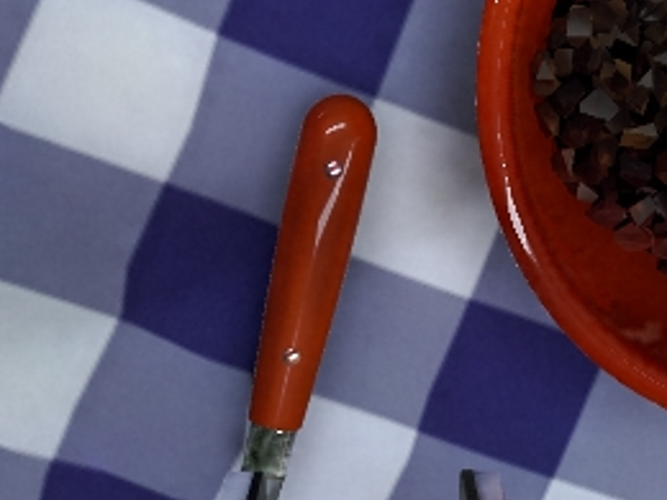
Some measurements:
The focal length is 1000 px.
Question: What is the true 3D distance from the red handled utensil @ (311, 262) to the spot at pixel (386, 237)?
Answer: About 24 mm apart.

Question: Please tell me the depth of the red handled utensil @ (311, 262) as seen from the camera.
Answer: About 254 mm from the camera.

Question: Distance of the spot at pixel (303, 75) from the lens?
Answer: Roughly 253 mm.

